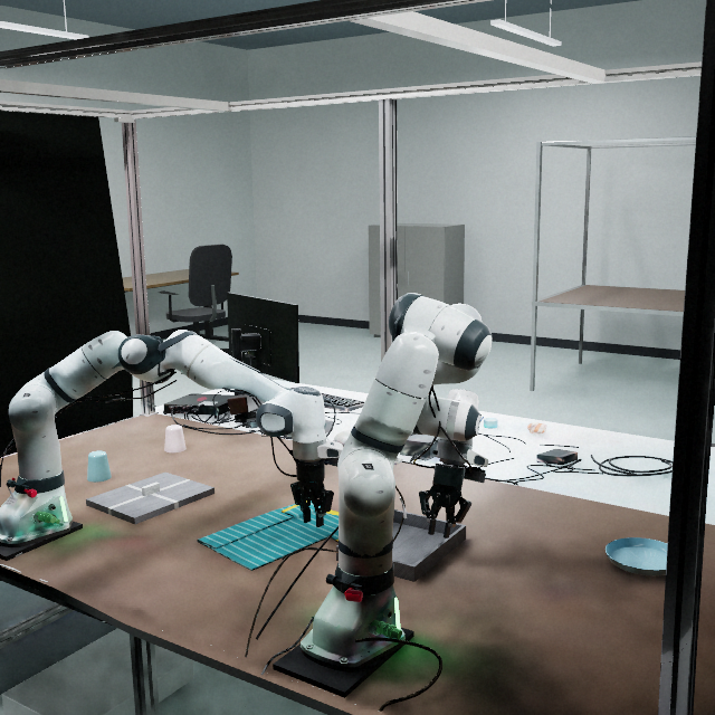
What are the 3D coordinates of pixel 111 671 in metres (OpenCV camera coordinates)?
(-0.803, 1.025, 2.733)

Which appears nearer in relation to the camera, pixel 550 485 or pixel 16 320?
pixel 550 485

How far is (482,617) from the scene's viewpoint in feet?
6.00

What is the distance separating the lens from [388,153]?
2618 millimetres

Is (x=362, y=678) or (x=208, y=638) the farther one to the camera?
(x=208, y=638)

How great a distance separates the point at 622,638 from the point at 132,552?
3.995 feet

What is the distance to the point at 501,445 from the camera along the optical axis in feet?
9.93

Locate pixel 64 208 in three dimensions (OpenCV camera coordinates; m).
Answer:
(-1.082, -0.551, 3.095)

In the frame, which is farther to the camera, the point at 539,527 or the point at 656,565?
the point at 539,527

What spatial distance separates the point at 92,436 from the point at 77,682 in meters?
0.90

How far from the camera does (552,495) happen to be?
2.52 meters

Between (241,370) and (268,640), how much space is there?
0.76m

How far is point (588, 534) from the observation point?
2244 mm

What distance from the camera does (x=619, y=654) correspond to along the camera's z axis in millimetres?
1679

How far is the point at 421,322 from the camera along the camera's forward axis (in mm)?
1662

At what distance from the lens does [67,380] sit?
87.27 inches

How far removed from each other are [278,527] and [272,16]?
1391mm
